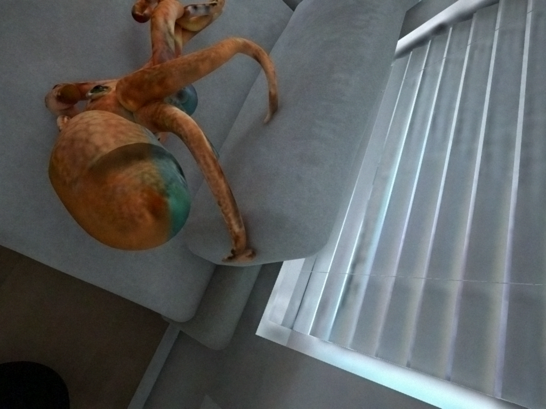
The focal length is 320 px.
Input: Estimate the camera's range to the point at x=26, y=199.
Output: 24.4 inches
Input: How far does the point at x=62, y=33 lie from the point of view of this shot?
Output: 27.2 inches
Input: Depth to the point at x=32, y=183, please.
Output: 24.7 inches
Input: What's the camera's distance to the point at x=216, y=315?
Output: 28.0 inches
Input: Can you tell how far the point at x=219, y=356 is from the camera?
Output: 30.4 inches
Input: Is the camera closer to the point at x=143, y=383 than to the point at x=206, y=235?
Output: no
